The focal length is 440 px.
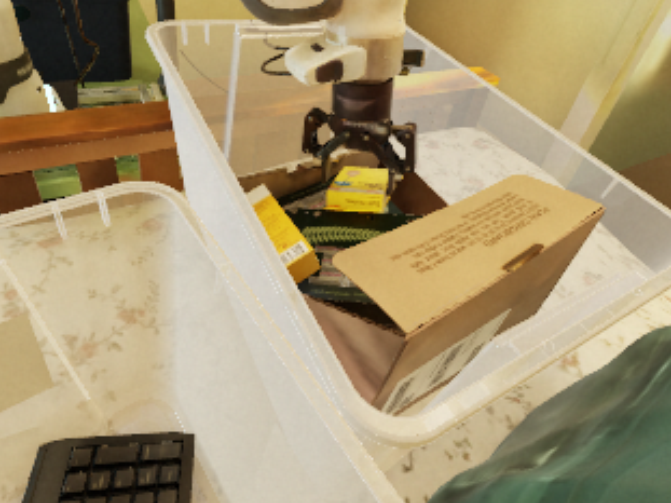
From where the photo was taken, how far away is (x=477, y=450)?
51.4 cm

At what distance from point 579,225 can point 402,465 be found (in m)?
0.300

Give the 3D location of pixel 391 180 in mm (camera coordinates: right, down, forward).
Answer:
(75, -101, 567)

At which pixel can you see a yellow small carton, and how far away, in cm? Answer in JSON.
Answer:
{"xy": [363, 193], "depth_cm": 58.5}

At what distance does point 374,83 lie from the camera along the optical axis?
0.467 metres

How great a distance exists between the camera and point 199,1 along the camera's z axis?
193.3 cm

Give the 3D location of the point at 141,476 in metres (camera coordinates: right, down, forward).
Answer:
(-0.170, 0.188, 0.440)

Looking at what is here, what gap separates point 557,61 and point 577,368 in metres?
1.747

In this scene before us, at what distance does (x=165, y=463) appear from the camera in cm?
45.6

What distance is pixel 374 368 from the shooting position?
0.358 meters

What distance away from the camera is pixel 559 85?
1860 millimetres

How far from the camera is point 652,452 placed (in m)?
0.247

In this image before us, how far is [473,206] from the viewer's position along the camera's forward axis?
436mm
